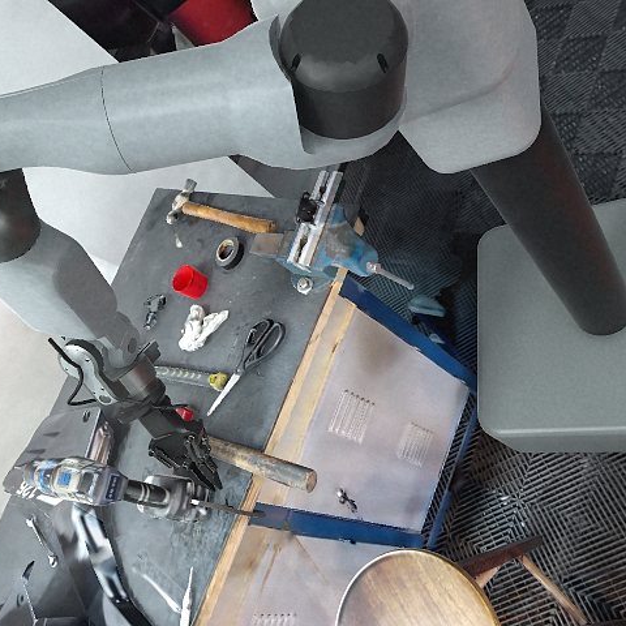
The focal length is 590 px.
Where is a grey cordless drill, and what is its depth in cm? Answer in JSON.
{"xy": [102, 483], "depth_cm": 77.1}
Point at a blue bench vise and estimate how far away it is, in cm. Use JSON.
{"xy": [311, 279], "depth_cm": 97.7}
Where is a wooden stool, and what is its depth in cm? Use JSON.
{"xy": [445, 600], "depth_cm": 86.6}
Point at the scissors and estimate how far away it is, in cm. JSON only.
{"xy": [256, 347], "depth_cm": 99.4}
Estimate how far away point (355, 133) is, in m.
0.484
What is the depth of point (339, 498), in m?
1.204
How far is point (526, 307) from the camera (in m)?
1.449
